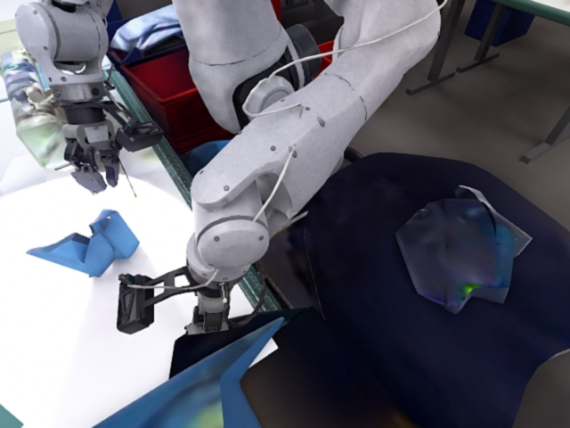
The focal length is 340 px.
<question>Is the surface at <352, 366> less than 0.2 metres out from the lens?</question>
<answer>No.</answer>
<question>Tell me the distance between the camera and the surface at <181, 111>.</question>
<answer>Roughly 1.403 metres.</answer>
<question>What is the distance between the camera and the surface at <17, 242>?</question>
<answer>Roughly 0.688 metres.</answer>
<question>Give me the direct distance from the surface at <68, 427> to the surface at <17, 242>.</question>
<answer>Roughly 0.404 metres.</answer>
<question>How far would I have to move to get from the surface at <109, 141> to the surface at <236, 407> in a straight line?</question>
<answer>Roughly 0.477 metres.</answer>
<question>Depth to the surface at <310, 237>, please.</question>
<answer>Roughly 0.821 metres.</answer>
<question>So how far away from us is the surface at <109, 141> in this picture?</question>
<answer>Roughly 0.589 metres.</answer>
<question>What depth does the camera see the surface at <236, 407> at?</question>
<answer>Roughly 0.445 metres.</answer>
